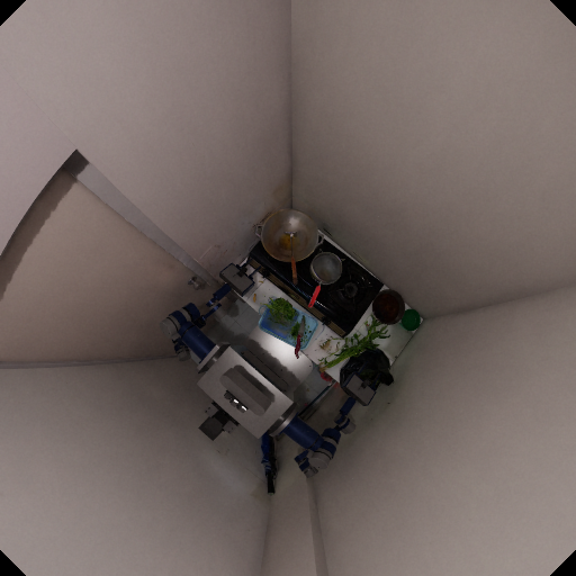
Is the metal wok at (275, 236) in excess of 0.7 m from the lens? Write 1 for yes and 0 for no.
1

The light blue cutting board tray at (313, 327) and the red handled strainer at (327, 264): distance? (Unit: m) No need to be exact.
0.4

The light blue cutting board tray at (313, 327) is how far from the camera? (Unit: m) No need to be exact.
1.5

